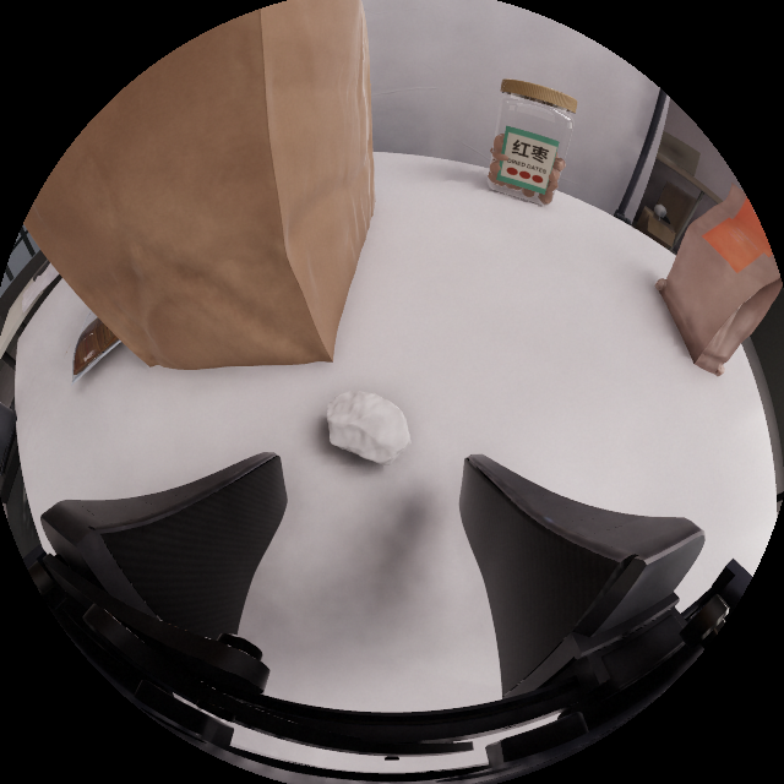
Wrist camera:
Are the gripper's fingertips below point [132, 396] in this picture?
Yes.
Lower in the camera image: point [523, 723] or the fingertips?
Point [523, 723] is lower in the camera image.
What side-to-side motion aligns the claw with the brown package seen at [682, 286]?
That's 0.296 m to the right.
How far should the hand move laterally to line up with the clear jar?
Just about 0.148 m to the right.
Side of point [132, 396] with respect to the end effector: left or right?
Left, no doubt.
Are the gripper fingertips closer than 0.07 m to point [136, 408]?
no
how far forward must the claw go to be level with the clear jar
That'd be 0.173 m.
